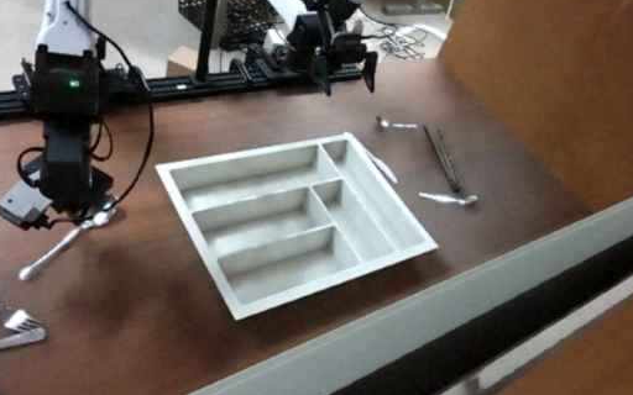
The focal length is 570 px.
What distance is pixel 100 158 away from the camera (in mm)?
850

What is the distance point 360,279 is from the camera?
1042 mm

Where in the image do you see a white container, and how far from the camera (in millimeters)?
(291, 224), 1084 millimeters

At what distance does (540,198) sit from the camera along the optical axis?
1.383 m

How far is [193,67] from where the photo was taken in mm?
2256

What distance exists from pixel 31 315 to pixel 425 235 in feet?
2.217

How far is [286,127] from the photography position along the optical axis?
4.195ft

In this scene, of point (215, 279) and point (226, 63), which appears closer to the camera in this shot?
point (215, 279)

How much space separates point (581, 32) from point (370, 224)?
734 millimetres

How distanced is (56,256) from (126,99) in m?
0.384

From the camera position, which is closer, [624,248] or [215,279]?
[624,248]

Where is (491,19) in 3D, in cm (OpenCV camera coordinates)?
(48.3, -49.2, 152.6)

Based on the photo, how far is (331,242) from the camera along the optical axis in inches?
41.68

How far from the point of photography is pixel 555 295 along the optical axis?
1.955 ft

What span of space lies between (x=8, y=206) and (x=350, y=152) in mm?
663

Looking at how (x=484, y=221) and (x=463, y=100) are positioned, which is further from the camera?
(x=463, y=100)

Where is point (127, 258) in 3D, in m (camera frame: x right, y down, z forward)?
(-0.301, 0.099, 0.939)

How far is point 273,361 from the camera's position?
466 mm
